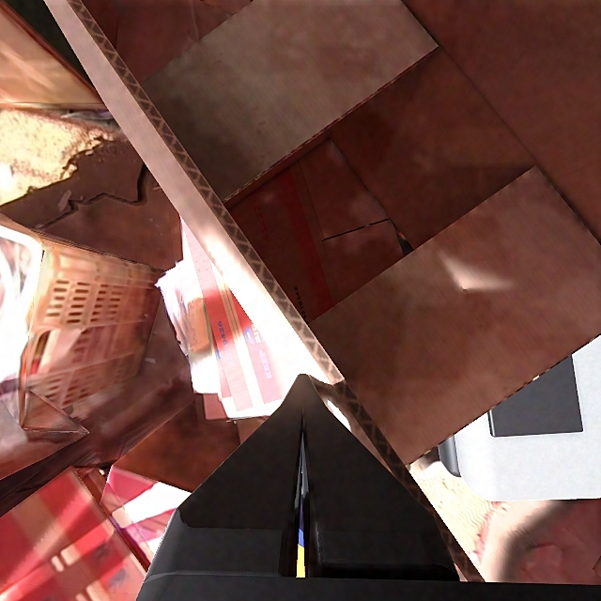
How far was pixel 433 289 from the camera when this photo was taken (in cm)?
20.4

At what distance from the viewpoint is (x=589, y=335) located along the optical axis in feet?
0.641

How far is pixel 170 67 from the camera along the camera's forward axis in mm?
226

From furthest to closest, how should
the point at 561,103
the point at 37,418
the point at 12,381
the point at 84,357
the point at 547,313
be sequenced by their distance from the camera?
the point at 84,357 → the point at 37,418 → the point at 12,381 → the point at 547,313 → the point at 561,103

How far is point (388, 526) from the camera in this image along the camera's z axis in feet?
0.122

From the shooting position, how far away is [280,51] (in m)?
0.220

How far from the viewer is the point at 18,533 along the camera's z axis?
351 millimetres

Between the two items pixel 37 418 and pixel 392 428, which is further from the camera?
pixel 37 418

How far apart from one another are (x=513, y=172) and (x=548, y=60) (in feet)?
0.305

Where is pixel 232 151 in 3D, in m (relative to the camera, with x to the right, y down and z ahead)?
(-0.061, -0.133, 0.218)

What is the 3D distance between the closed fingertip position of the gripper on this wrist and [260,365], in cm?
37.5

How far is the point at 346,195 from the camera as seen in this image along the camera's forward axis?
1.559ft

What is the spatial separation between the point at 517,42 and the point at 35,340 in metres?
0.705

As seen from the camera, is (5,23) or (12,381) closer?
(12,381)

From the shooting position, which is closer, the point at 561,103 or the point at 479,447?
the point at 561,103

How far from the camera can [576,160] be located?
0.568 ft

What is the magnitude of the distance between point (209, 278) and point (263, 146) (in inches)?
12.53

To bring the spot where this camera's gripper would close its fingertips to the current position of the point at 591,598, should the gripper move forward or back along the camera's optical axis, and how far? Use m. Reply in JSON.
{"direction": "back", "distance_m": 0.083}

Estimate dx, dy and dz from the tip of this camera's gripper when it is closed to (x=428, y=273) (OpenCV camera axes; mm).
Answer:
(107, -62, 91)

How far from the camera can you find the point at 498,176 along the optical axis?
0.782ft

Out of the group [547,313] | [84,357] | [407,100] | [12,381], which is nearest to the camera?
[547,313]

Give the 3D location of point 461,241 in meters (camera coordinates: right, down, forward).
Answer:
(0.135, -0.049, 0.204)

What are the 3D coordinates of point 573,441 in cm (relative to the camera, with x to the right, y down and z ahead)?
(48.3, 25.0, 43.0)

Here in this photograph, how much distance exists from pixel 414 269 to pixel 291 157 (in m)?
0.378

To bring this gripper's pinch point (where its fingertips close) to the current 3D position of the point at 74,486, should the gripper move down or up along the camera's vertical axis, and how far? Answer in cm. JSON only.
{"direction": "down", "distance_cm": 25.9}

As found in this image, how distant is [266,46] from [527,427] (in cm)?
66.5

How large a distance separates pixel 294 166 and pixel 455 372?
454mm
